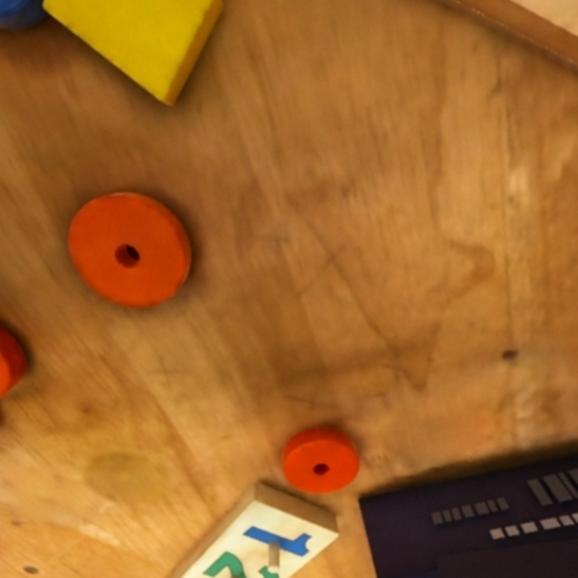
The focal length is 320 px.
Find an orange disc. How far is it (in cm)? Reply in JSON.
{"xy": [312, 468], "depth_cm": 15.2}
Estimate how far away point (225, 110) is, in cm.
9.7
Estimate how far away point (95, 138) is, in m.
0.100
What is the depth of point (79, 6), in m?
0.078
